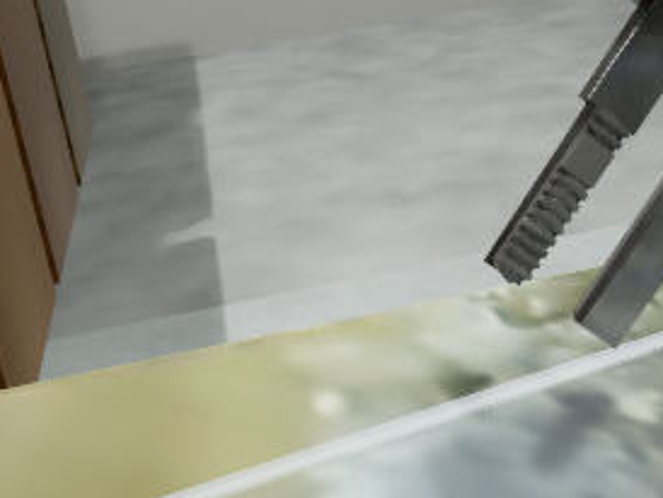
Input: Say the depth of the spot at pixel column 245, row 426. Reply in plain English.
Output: About 1.4ft from the camera.
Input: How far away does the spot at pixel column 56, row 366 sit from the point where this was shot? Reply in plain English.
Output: The spot at pixel column 56, row 366 sits about 6.8ft away.
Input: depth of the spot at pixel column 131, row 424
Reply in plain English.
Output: Depth: 1.5ft.
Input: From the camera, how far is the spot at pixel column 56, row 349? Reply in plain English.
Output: Around 7.0ft.
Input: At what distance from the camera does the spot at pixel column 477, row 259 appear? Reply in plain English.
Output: Somewhere near 7.3ft.
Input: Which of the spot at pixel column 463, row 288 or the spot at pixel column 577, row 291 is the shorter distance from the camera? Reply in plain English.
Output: The spot at pixel column 577, row 291.
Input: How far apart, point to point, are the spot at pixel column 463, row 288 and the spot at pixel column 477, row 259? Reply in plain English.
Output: Around 0.4ft.
